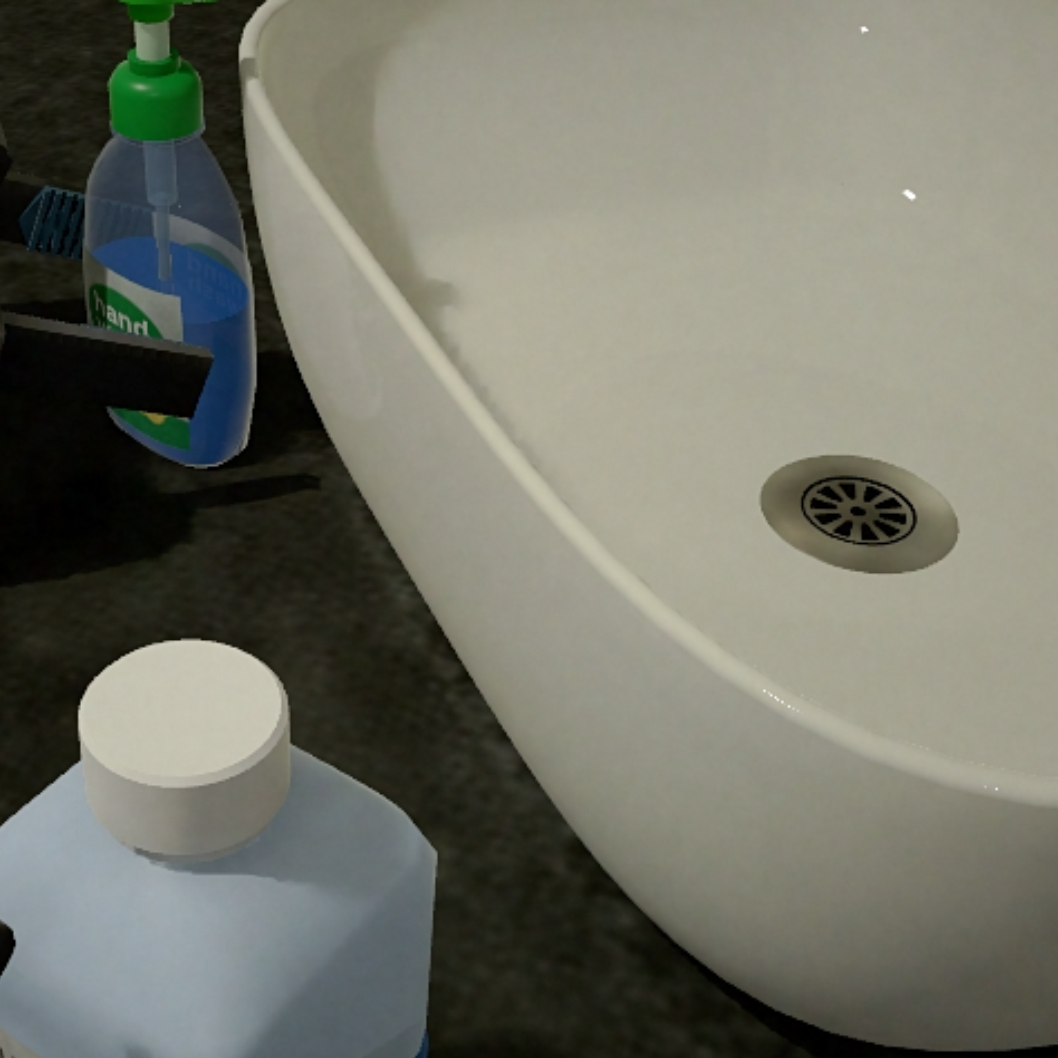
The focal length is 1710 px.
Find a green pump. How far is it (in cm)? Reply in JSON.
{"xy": [146, 79], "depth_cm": 52.5}
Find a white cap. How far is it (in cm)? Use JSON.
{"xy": [193, 737], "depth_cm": 26.5}
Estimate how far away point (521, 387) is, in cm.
60.3
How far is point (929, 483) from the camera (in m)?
0.572
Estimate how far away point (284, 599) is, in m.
0.543
